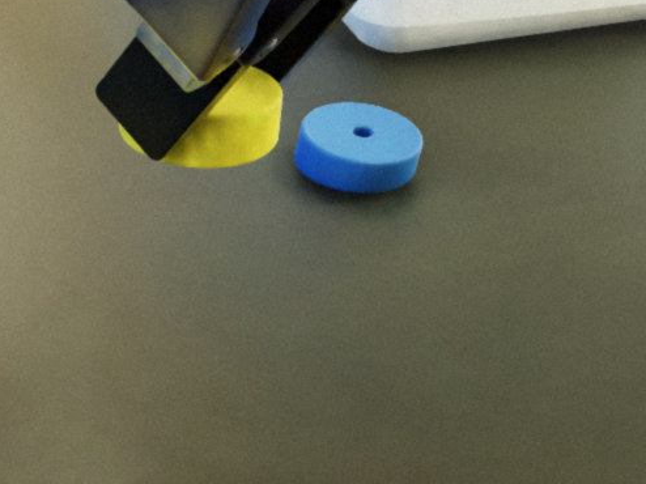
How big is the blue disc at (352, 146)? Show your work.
Real span: about 3.5 cm
Opposite edges: (299, 133), (416, 162)
Span in pixels = sqrt((416 - 299)^2 + (162 - 133)^2) = 121 px
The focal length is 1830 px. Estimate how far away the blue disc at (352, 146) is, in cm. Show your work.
Depth = focal length * real span / span in pixels = 1830 * 3.5 / 121 = 52.9 cm
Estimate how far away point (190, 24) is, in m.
0.333
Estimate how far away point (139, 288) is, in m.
0.480
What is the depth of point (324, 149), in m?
0.530
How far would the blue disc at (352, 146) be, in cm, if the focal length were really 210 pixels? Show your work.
Depth = focal length * real span / span in pixels = 210 * 3.5 / 121 = 6.1 cm
